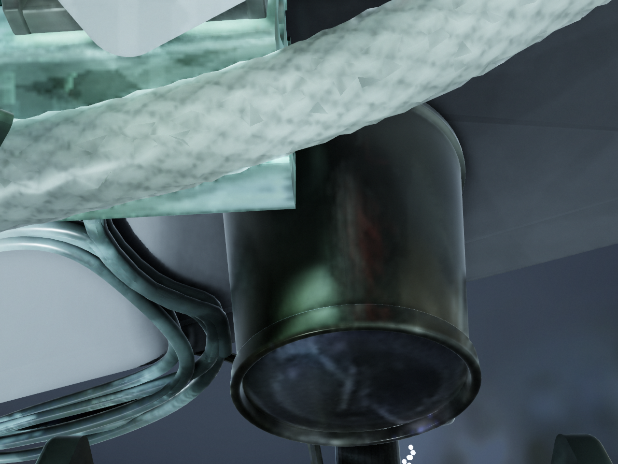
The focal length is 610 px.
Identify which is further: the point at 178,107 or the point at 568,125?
the point at 568,125

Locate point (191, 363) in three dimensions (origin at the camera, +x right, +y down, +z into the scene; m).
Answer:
(-0.044, 0.049, 0.230)

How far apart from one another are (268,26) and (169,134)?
2.3cm

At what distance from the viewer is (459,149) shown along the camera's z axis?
16.8 centimetres

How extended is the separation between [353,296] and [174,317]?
0.377ft

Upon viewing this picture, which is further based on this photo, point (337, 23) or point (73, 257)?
point (73, 257)

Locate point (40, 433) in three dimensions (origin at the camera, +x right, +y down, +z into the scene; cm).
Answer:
(-12.0, 9.0, 27.5)

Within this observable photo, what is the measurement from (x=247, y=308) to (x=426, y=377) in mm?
42

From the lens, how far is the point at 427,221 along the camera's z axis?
13.8 cm

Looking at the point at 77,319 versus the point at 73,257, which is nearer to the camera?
the point at 73,257

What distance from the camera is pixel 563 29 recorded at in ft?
0.48

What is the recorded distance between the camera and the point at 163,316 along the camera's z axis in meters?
0.21

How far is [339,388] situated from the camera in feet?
0.45

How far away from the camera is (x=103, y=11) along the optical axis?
0.08 m

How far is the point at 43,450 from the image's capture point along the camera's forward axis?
10.4cm

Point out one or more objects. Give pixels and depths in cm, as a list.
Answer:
- cable coil (150, 405): 25.3 cm

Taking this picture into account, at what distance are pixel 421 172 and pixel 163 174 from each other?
0.244 ft

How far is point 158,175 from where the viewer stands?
89mm
